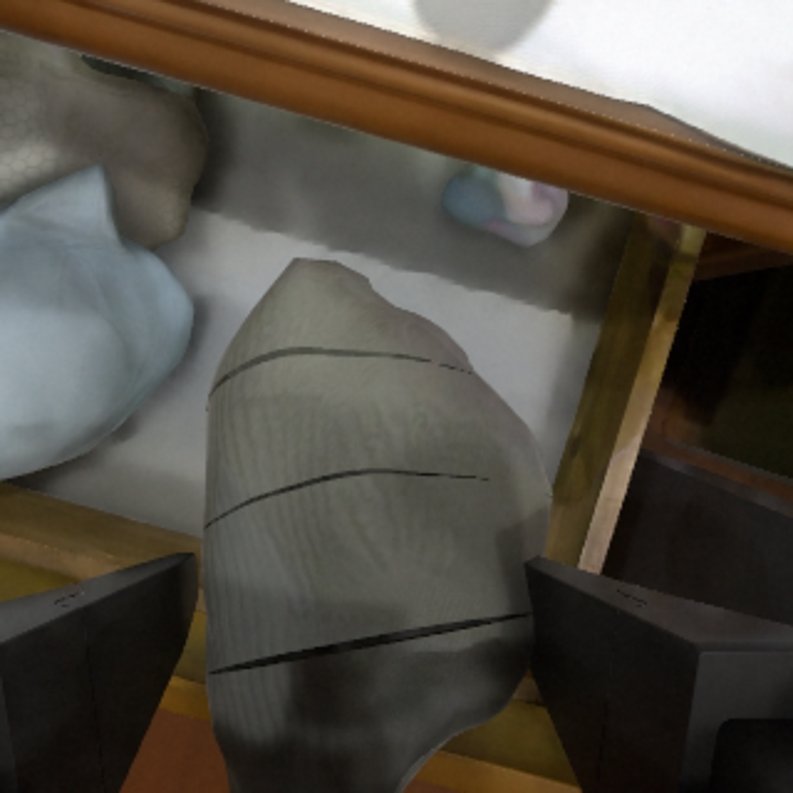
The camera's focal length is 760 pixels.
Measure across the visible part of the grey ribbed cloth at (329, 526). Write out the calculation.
Real size ≈ 7.0 cm
Opposite edges: (203, 522), (547, 535)
Size in the image = √((547 − 203)² + (535 − 522)²) = 344 px
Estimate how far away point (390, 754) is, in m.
0.129
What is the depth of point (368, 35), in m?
0.163
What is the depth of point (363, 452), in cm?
12.9
